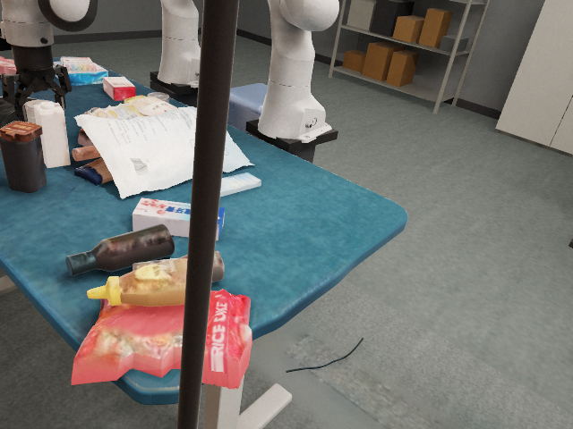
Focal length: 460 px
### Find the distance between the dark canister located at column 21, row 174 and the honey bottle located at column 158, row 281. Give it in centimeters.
42.8 centimetres

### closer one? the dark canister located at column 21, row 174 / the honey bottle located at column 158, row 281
the honey bottle

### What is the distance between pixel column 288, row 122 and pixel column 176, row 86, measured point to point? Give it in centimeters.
47.9 centimetres

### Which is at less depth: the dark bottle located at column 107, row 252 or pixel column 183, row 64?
the dark bottle located at column 107, row 252

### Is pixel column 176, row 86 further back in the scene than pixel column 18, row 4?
yes

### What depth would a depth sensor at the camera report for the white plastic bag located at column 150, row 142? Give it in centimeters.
98.0 centimetres

